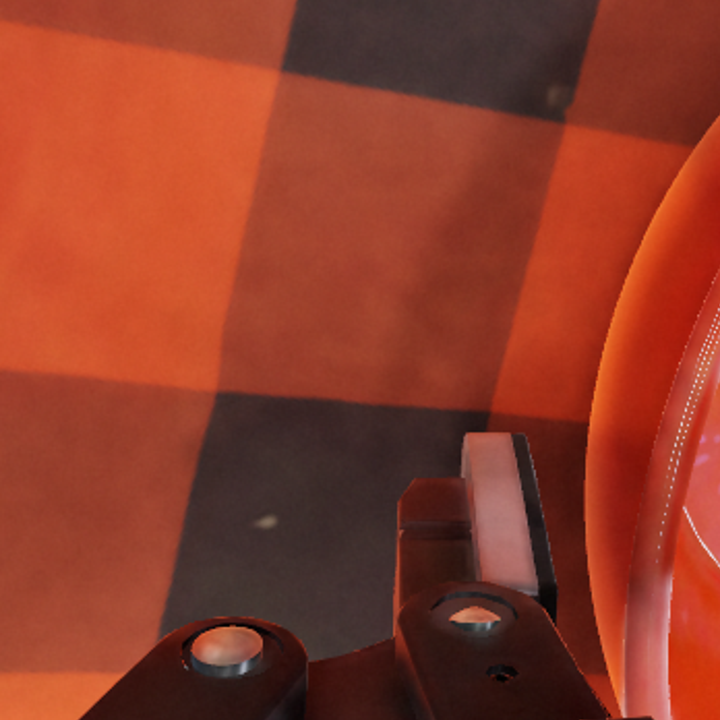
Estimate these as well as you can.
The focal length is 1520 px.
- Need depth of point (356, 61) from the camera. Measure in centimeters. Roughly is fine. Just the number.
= 18
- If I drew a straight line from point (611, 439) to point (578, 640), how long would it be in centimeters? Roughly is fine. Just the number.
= 6
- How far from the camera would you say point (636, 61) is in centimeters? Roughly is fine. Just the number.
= 20
